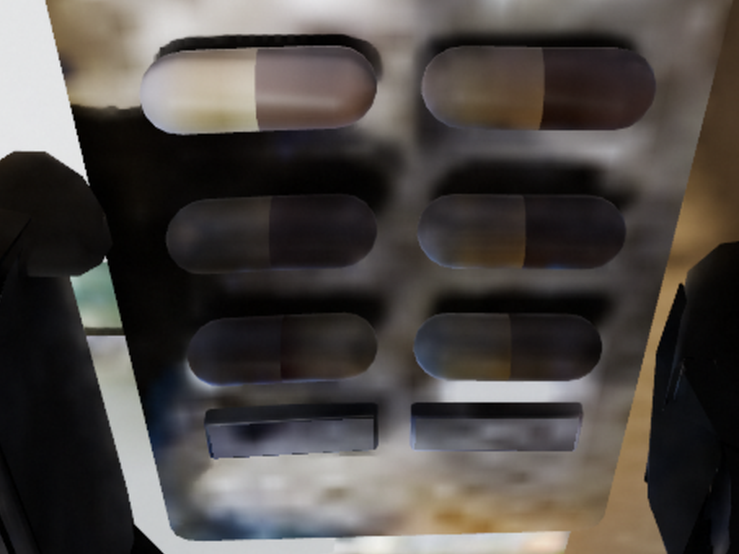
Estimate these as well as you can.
(1) what is distance of pixel (376, 385) to the camera
In metres, please.
Solution: 0.134 m.
(2) Which is nearer to the camera, would you say: pixel (97, 326) or pixel (442, 93)?
Solution: Pixel (442, 93).
(3) From the camera, how far is pixel (723, 476)? In metres, please.
Solution: 0.102 m.
(4) Please estimate how far pixel (395, 338) lies from pixel (442, 93). In metres, please.
Solution: 0.039 m.
(5) Tell me if pixel (625, 312) is nearer to the camera than 0.2 m.
Solution: Yes.
(6) Roughly how far is pixel (397, 162) from pixel (723, 476) in the actual scene? In metres, please.
Solution: 0.043 m.
(7) Estimate how far pixel (376, 385) lies from pixel (97, 326) in the physical scene. In metres, please.
Solution: 0.136 m.
(8) Distance of pixel (397, 162) from the lens? In metres, please.
Solution: 0.110 m.
